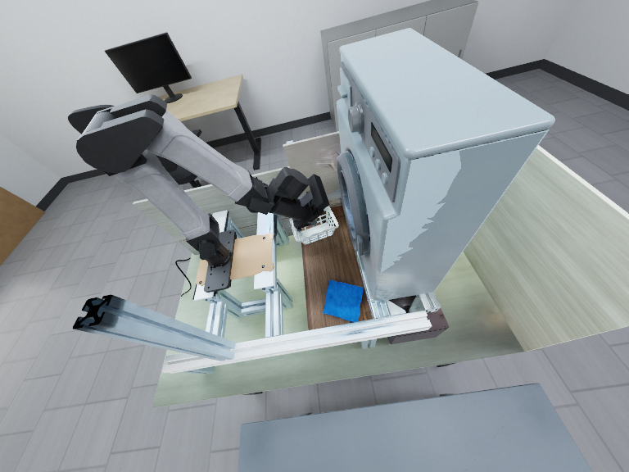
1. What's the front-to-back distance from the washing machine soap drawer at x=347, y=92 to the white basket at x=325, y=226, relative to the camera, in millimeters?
373
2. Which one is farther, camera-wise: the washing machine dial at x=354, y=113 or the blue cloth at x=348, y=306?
blue cloth
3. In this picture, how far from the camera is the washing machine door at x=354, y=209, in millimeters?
428
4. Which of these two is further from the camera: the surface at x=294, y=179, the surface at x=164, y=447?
surface at x=164, y=447
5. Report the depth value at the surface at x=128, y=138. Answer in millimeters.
320
